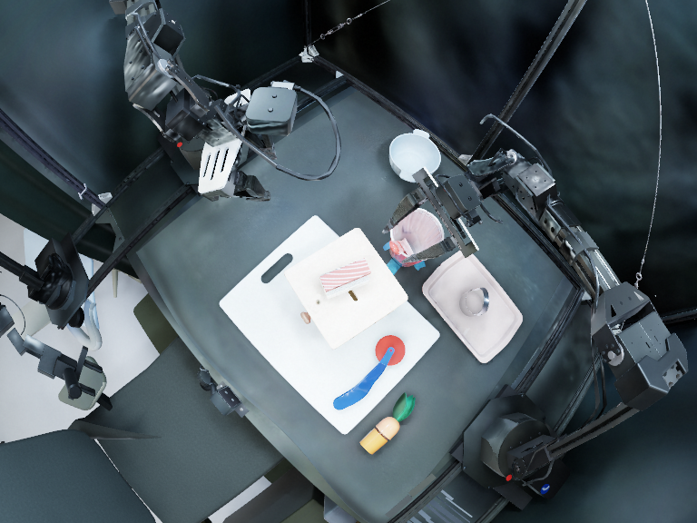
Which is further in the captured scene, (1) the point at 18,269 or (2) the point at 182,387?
(2) the point at 182,387

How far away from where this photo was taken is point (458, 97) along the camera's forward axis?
57.0cm

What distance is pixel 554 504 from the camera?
0.41 metres

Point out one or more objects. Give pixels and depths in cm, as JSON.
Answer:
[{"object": "toy salmon slice", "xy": [340, 273], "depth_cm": 45.9}, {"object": "wooden drawer box", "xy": [374, 298], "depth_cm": 48.5}, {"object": "bowl", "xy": [403, 160], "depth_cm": 69.5}, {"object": "metal cutter", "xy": [485, 295], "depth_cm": 53.6}, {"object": "blue handled utensil", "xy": [388, 355], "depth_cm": 54.7}, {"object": "shallow pink tray", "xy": [495, 323], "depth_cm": 59.4}]

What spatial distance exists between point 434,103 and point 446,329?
515 mm

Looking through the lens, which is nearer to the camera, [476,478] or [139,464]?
[476,478]

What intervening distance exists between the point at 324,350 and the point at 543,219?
43.4 centimetres

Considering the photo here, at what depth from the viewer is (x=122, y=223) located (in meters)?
0.62

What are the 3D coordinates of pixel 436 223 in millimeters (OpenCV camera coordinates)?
(162, -69, 539)

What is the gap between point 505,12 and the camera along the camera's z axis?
1.117ft

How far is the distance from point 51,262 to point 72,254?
0.14 metres

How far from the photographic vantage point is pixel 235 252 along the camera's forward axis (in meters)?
0.61

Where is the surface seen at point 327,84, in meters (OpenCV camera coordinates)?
(-0.059, -0.487, 0.743)

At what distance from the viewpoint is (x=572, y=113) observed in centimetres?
39.0

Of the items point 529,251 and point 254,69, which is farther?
point 254,69

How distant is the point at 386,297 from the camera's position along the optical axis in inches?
19.15

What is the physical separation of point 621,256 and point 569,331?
0.745 ft

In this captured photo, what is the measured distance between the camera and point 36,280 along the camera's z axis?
0.41 meters
